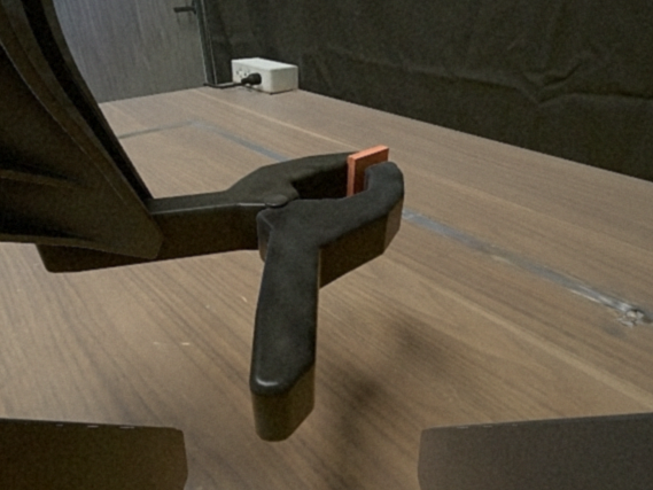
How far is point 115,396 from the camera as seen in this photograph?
0.224m

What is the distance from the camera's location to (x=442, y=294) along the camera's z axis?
30.4 centimetres

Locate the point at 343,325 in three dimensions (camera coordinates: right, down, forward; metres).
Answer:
(0.011, 0.054, 0.274)

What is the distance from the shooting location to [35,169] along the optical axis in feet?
0.435

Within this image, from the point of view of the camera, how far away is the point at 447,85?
0.619 meters

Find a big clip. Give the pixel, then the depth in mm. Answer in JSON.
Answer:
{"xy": [289, 219], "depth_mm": 159}

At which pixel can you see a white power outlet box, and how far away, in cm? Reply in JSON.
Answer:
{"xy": [259, 77], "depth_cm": 81.5}

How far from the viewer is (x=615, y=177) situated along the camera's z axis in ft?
1.607

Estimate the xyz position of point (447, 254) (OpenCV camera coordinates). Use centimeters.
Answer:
(10.0, 0.8, 34.9)

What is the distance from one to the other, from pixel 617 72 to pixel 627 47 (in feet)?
0.084

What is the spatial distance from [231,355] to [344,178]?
0.128 m

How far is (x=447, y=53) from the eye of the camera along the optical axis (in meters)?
0.603

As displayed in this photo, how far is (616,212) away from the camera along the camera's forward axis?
1.361 feet

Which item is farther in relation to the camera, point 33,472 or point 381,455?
point 381,455

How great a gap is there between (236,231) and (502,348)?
18.4 cm

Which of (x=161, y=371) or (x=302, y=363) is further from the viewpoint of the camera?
(x=161, y=371)

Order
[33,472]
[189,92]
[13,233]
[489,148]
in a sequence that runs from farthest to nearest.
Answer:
[189,92], [489,148], [13,233], [33,472]

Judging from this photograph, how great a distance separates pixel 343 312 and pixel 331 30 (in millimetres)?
620

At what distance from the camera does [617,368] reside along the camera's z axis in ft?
0.811
